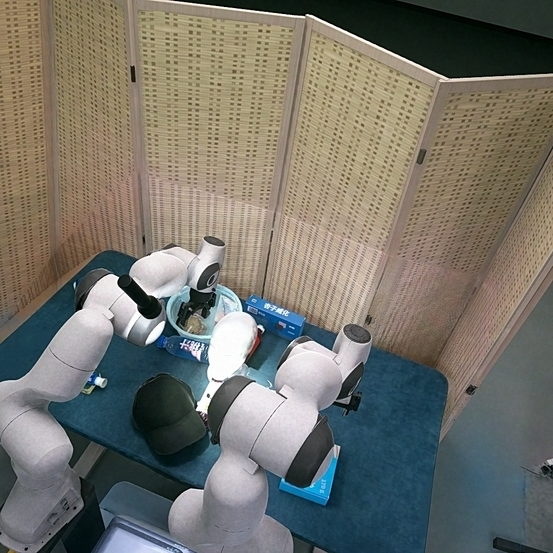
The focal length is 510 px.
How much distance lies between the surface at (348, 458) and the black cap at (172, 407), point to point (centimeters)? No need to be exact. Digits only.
55
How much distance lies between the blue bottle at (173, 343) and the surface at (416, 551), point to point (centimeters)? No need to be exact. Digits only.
94
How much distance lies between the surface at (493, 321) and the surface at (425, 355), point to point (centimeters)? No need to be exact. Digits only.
62
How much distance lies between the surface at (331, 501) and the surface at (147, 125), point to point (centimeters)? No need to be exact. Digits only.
129
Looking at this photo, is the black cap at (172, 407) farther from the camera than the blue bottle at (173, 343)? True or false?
false
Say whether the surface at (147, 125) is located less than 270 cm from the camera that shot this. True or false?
true
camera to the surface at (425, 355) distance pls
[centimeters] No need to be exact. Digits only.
224
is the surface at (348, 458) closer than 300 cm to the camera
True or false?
true
